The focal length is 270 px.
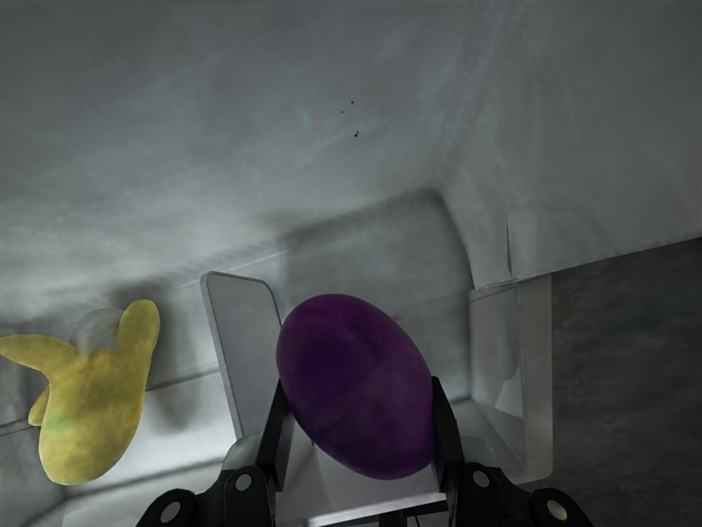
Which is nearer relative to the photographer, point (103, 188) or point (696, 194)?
point (696, 194)

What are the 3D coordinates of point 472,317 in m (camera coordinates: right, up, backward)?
(0.091, -0.041, -0.204)

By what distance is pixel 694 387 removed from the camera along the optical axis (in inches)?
35.38

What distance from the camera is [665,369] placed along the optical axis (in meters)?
0.917

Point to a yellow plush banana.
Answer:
(85, 397)

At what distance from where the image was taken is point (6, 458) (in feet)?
0.744

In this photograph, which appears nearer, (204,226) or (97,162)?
(97,162)

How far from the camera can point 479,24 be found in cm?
9.3

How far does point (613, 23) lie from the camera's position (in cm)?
6.2

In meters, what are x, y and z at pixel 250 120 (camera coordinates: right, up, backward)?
(-0.039, 0.056, -0.106)

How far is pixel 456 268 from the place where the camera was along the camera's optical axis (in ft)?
0.715

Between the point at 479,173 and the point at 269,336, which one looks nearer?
the point at 479,173

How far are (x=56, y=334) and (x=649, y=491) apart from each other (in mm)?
1551

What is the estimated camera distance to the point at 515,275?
0.417ft

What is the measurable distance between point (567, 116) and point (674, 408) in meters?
1.399

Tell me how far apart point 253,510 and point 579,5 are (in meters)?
0.158

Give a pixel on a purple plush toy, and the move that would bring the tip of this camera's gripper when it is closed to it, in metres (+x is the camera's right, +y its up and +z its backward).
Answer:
[349, 390], offset (-0.004, 0.013, 0.036)

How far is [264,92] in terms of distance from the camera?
0.096 meters

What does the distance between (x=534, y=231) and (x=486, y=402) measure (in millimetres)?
119
